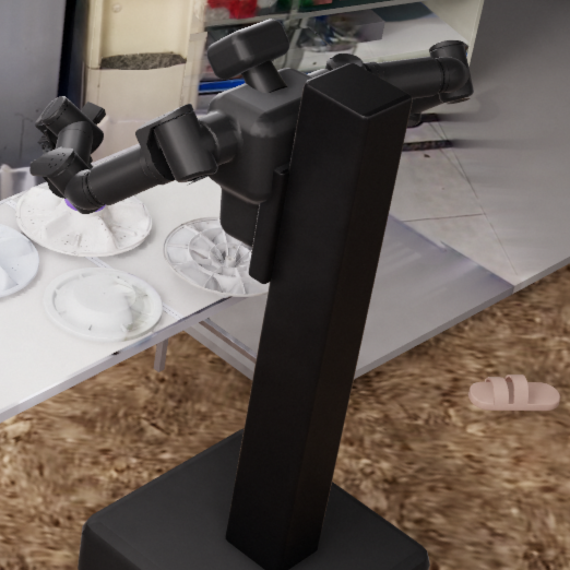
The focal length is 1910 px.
So is the white plastic disc located at 113,297 further from the camera than 6.7 m, would you say? Answer yes or no.
no

Let me know whether the point at 372,398 is farther from the camera than 3 m. Answer yes or no.
yes

From this vantage point, how far off is the point at 380,306?
5.49 m

Give the depth of the point at 182,531 relative to the camera.
4.27 m

At what distance from the camera does the point at 114,508 appear?
4.30 m

Depth estimate for the point at 64,440, please.
4.86 m

